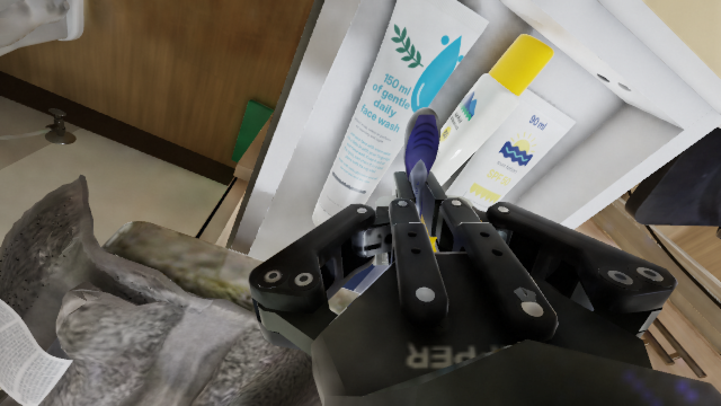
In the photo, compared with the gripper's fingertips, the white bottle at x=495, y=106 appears higher.
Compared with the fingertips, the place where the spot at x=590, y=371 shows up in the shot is lower.
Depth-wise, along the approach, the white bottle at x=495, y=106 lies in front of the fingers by 3.5cm.
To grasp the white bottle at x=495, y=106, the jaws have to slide right.
